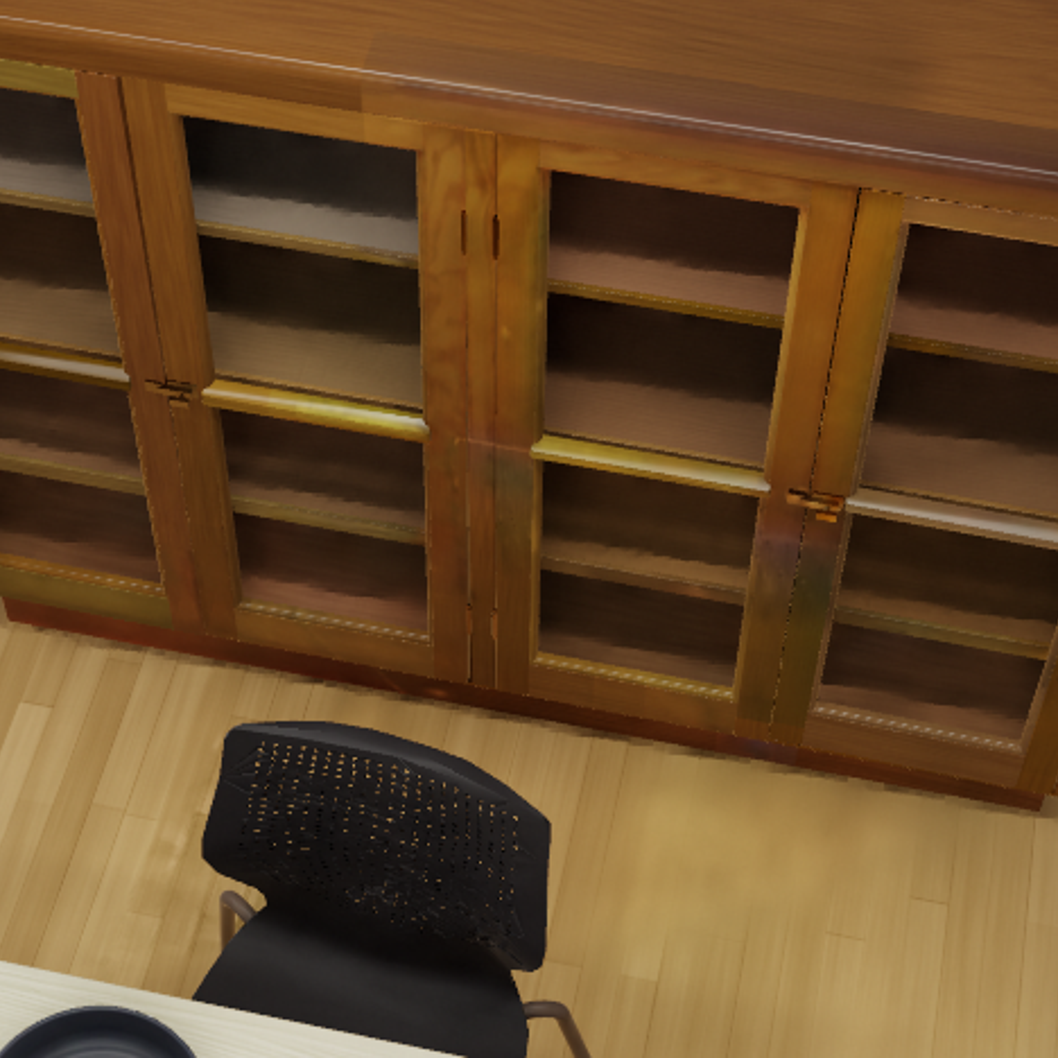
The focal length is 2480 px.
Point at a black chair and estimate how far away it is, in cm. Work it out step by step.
Pixel: (460, 946)
Endpoints: (201, 847), (546, 919)
Apparent size = √((546 − 201)² + (919 − 847)²) = 352 px
Actual size ≈ 45.3 cm
Depth = focal length × actual size ÷ apparent size = 2480 × 45.3 ÷ 352 = 319.2 cm
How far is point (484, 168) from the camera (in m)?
2.988
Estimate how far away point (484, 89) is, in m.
2.896
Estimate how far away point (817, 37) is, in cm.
292.6
